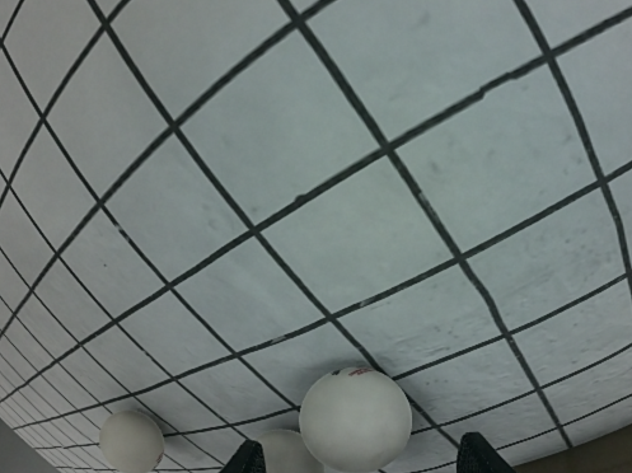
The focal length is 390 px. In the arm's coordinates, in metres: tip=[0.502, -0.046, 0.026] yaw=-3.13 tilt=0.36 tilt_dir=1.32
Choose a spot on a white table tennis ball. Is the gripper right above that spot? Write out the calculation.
White table tennis ball: pixel (125, 432)
Going straight down, the gripper lands at: (370, 388)
Offset right in the picture ≈ -0.128 m
Offset up in the picture ≈ -0.051 m
Picture right, in the arm's axes = (cos(yaw), sin(yaw)) = (cos(-3.13), sin(-3.13)) = (-1.000, -0.012)
Picture up, in the arm's axes = (-sin(yaw), cos(yaw)) = (0.012, -1.000)
Move = offset right × picture right + offset up × picture up = -0.128 × (-1.000, -0.012) + (-0.051) × (0.012, -1.000) = (0.127, 0.053) m
Target = tip + move = (0.502, -0.046) + (0.127, 0.053) = (0.629, 0.007) m
Distance to move = √(0.127² + 0.053²) = 0.138 m
Lined up (within 0.02 m)? 0.138 ≥ 0.02, so no
